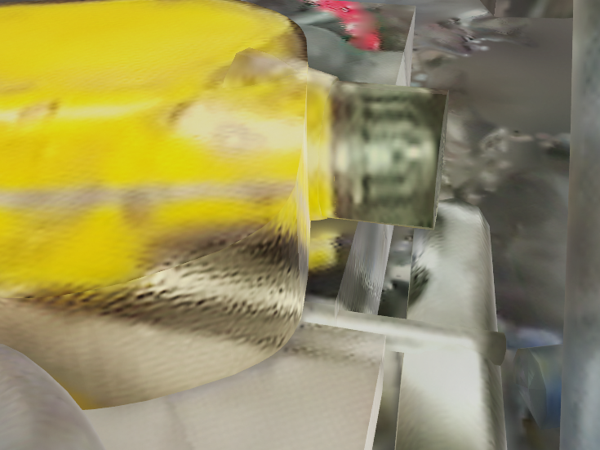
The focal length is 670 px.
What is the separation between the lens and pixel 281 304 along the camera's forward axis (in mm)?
140

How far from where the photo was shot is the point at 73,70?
188 mm

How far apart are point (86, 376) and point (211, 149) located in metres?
0.055

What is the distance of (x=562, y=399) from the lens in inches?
6.70

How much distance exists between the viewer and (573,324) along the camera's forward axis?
0.528 ft

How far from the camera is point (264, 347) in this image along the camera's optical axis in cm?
14.0

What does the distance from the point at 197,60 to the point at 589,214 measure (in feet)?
0.363

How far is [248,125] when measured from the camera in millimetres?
158

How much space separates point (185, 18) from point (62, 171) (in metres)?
0.085

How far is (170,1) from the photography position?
0.747 ft

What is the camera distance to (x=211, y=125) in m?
0.159

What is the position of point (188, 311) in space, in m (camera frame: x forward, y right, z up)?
(0.127, -0.021, -0.016)

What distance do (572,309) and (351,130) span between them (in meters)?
0.071

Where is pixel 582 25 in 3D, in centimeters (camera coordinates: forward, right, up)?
(14.7, 6.3, 4.4)

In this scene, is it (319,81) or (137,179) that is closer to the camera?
(137,179)

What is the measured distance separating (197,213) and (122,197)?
0.71 inches

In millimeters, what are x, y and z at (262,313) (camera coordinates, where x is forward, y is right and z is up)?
(136, -8, -18)

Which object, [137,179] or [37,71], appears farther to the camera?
[37,71]

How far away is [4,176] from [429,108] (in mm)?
100

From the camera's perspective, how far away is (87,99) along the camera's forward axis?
0.174 meters
